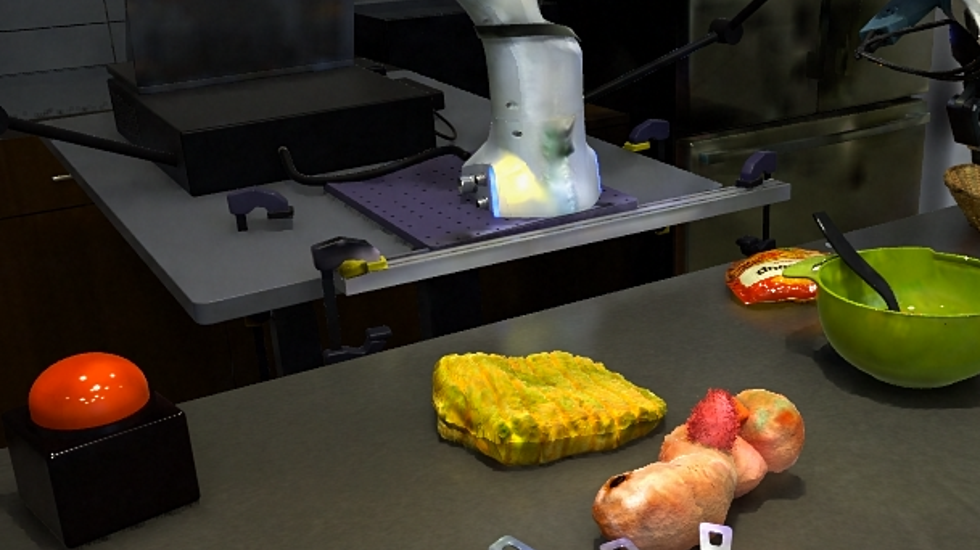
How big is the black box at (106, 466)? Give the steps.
Actual span ≈ 13.1 cm
Opposite edges: (65, 358), (130, 527)
Span in the image = √((130 − 65)² + (527 − 358)²) = 181 px
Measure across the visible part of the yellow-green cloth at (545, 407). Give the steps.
Actual span ≈ 19.1 cm
Opposite edges: (436, 410), (665, 405)
Span in the image = √((665 − 436)² + (410 − 405)²) = 229 px
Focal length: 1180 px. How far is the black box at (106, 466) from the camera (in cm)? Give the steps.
Depth = focal length × actual span ÷ span in the image = 1180 × 13.1 ÷ 181 = 85.4 cm
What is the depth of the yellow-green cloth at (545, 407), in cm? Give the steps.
Depth = focal length × actual span ÷ span in the image = 1180 × 19.1 ÷ 229 = 98.4 cm
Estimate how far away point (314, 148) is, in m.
1.650
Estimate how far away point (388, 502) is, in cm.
89.6
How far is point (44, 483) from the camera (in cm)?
83.6
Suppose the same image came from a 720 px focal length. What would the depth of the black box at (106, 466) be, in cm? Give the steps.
Depth = focal length × actual span ÷ span in the image = 720 × 13.1 ÷ 181 = 52.1 cm
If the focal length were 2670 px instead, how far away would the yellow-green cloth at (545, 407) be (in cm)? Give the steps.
Depth = focal length × actual span ÷ span in the image = 2670 × 19.1 ÷ 229 = 222.7 cm
